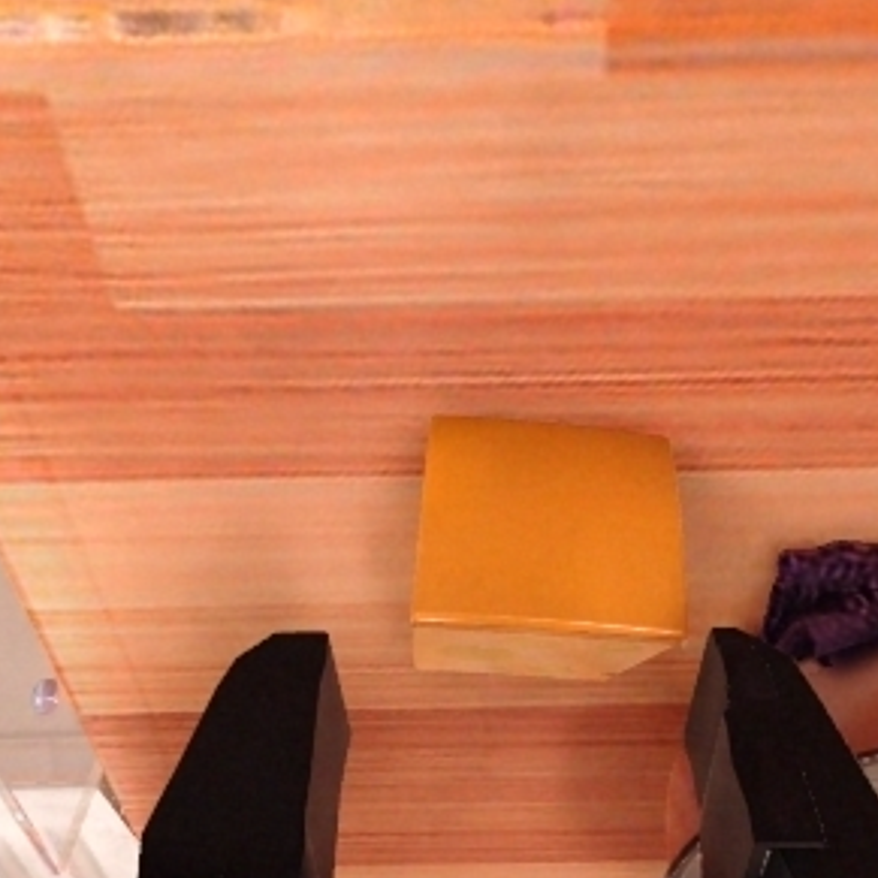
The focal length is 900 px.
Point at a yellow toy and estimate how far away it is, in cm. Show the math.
Position in the image: (514, 508)
Endpoints: (420, 541), (684, 558)
Size in the image = √((684 − 420)² + (558 − 541)²) = 265 px
Real size ≈ 3.8 cm
Distance = focal length × real size / size in the image = 900 × 3.8 / 265 = 12.9 cm
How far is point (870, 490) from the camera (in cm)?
15.3
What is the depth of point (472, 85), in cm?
11.3
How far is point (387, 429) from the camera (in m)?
0.14
